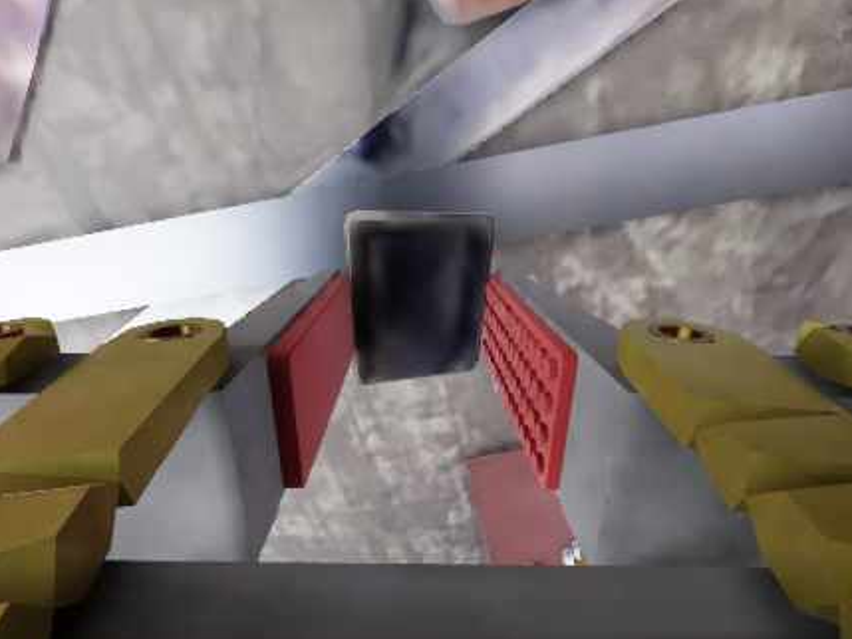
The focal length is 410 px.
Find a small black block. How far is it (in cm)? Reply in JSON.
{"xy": [441, 298], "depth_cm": 10.3}
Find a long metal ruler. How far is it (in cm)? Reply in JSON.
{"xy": [831, 135], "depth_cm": 13.5}
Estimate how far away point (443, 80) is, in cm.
13.1
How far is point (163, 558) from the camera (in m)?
0.047
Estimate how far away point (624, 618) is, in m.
0.020
